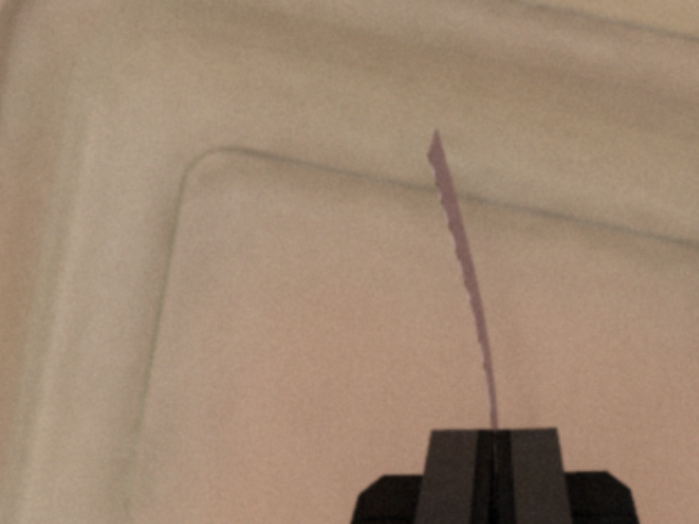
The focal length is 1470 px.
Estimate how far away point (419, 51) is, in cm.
19.2
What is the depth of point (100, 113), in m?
0.189
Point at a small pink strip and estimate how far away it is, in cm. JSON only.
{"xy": [463, 256], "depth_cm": 15.9}
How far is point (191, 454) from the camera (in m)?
0.195
